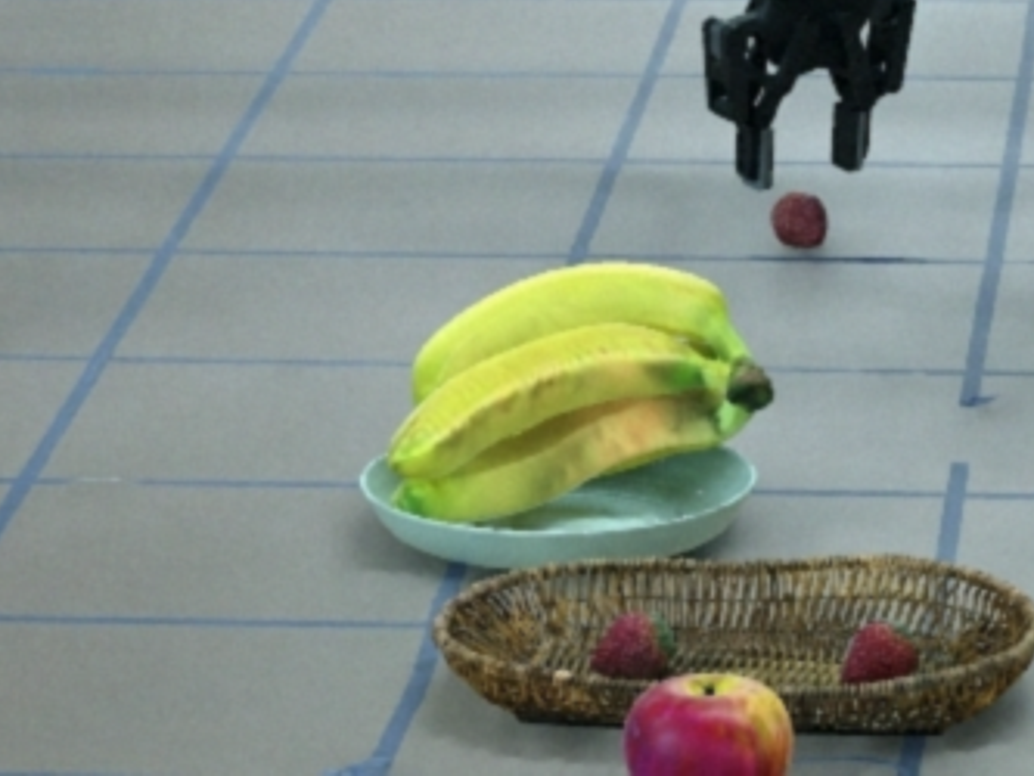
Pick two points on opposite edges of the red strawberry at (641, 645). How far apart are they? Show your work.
True size ~ 3.7 cm
Edges: (596, 645), (676, 645)
Size in pixels = 676 - 596 = 80 px
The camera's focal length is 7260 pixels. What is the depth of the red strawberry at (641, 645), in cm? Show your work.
Depth = focal length * true size / size in pixels = 7260 * 3.7 / 80 = 335.8 cm
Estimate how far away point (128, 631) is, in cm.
347.9
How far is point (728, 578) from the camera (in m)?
3.55
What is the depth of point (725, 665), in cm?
337.8
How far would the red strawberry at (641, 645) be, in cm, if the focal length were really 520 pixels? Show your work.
Depth = focal length * true size / size in pixels = 520 * 3.7 / 80 = 24.1 cm
